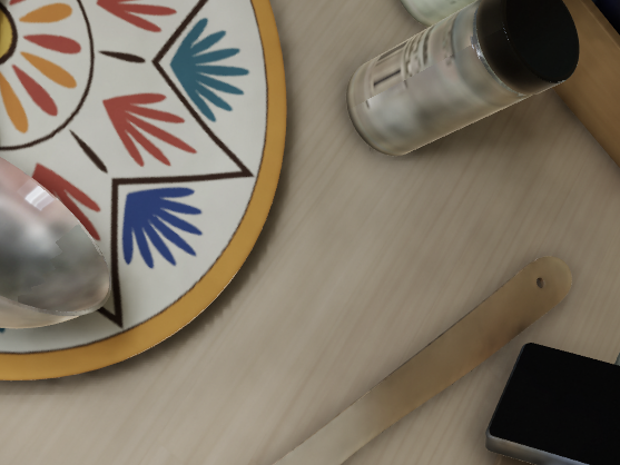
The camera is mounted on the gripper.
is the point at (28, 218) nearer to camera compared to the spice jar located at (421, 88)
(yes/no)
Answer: yes
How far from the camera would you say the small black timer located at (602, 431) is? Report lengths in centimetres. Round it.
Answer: 57cm
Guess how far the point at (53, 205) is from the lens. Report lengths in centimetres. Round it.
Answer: 47cm
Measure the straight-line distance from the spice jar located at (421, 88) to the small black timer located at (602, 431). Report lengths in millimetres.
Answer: 175mm
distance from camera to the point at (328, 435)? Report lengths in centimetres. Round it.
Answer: 54cm
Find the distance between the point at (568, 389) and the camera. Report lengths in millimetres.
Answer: 591mm
